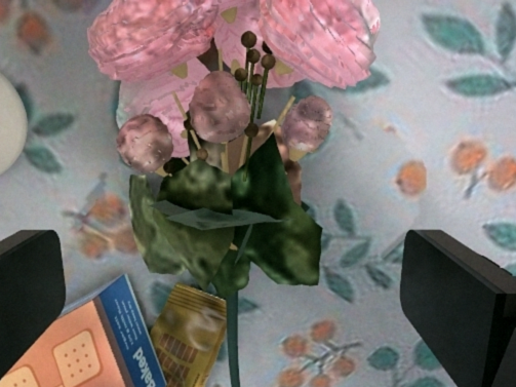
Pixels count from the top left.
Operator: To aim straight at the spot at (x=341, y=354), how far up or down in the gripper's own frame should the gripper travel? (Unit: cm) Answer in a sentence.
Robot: Offset is 14.8 cm down.
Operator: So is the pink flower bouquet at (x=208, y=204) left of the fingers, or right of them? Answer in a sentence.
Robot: It's left for the pink flower bouquet.
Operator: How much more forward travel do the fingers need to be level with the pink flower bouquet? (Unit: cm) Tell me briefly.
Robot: 9.4 cm from the fingertips.
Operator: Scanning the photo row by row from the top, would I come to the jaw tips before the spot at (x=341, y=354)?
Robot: Yes.
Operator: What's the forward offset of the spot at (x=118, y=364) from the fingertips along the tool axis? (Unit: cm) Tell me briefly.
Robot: 11.8 cm or so.
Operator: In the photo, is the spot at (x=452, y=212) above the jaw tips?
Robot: Yes.
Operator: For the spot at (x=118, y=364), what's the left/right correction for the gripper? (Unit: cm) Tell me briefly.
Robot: 7.8 cm left, more or less.
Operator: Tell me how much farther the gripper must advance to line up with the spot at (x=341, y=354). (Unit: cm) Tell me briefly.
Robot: The spot at (x=341, y=354): 17.4 cm.
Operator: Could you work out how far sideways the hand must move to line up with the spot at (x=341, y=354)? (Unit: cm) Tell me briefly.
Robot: 7.4 cm right, approximately.
